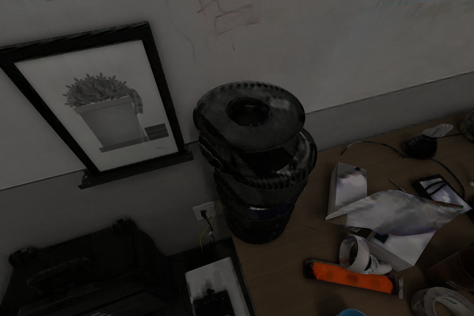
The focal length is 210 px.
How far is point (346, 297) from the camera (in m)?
0.547
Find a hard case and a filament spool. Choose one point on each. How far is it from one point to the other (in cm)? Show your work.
Hard case: at (129, 289), depth ~ 77.8 cm
Filament spool: at (241, 133), depth ~ 35.2 cm
Difference in the image plane ~ 62.2 cm
Depth difference = 77.8 - 35.2 = 42.6 cm
Straight-line distance = sqrt(difference in the image plane**2 + depth difference**2) = sqrt(62.2**2 + 42.6**2) = 75.4 cm
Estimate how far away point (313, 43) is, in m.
0.517
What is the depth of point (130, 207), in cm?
81.9
